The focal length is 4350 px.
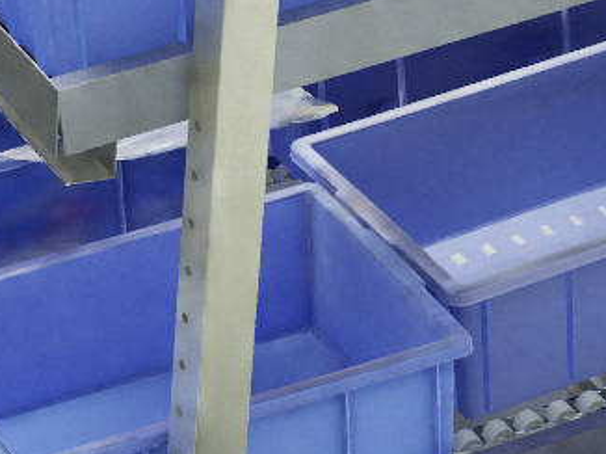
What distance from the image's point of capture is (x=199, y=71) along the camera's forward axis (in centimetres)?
387.8

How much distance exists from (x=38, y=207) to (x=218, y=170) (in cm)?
77.4

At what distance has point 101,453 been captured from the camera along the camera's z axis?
408.2 centimetres

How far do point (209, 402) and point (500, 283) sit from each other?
0.425m

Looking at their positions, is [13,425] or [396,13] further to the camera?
[13,425]

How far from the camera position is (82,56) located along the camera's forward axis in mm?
3885

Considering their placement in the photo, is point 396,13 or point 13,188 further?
point 13,188

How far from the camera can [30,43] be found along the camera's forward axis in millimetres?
3950

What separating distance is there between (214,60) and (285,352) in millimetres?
730

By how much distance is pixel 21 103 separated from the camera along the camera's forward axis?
12.966ft

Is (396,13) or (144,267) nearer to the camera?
(396,13)

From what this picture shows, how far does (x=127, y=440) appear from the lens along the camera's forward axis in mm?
4093

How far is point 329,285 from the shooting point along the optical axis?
4.486 meters

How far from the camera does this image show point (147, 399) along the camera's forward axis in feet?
14.613

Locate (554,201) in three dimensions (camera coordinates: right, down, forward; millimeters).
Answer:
(274, -27, 4736)

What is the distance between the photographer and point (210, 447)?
13.207 ft

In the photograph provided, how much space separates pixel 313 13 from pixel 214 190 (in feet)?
0.635

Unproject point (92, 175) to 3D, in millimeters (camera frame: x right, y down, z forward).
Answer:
(-191, -46, 3941)

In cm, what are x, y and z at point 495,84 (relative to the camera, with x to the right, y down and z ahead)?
(20.5, -15.2, 463.6)

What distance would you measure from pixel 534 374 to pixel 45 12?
77.9 cm

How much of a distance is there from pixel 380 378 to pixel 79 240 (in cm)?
60.0
